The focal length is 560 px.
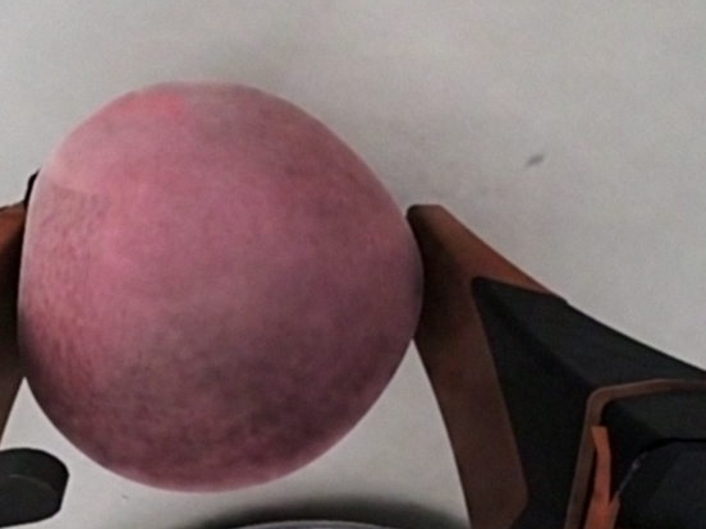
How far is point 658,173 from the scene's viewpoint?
0.23m

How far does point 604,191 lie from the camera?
8.93 inches

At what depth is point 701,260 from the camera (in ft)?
0.84

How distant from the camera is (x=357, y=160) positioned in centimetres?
10.4

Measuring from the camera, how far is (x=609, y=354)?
84mm

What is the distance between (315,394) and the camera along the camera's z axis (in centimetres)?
8.6

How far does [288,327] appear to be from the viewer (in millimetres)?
81

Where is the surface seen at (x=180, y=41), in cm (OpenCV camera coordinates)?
(-5.4, -6.9, 15.6)

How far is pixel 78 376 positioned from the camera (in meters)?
0.08

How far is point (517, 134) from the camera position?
0.20 m
